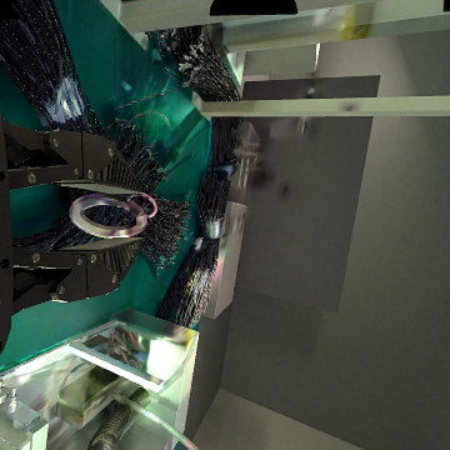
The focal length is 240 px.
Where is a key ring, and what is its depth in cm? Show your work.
Position in the image: (85, 203)
Endpoints: (113, 194), (114, 237)
Apparent size = sqrt((114 - 113)^2 + (237 - 194)^2) = 43 px
Physical size ≈ 3.7 cm
Depth = focal length * physical size / apparent size = 240 * 3.7 / 43 = 20.7 cm
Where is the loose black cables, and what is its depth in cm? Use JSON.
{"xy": [208, 63], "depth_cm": 58.9}
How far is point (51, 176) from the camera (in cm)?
10.1
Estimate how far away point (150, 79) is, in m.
0.492
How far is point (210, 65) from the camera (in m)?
0.595
